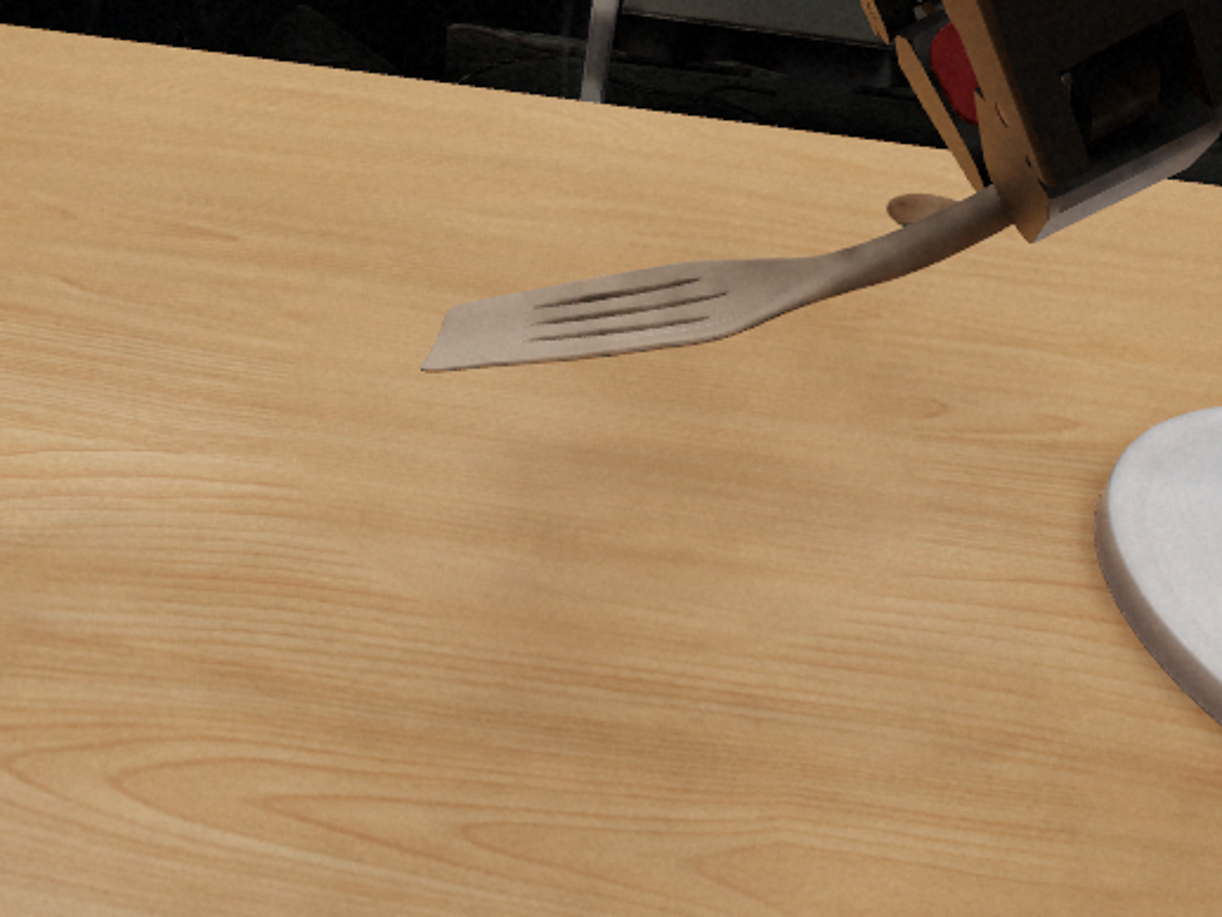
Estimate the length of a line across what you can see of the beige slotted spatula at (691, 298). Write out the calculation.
Real span ≈ 15.3 cm
Opposite edges: (425, 358), (1006, 228)
Span in the image = sqrt((1006 - 425)^2 + (358 - 228)^2) = 595 px
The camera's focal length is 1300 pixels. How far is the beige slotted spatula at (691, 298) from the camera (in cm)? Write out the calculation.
Depth = focal length * real span / span in the image = 1300 * 15.3 / 595 = 33.4 cm
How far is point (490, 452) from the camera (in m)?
0.449
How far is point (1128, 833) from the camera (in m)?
0.345
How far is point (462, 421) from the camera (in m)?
0.462
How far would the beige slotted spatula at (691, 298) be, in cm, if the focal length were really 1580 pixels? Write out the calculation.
Depth = focal length * real span / span in the image = 1580 * 15.3 / 595 = 40.6 cm
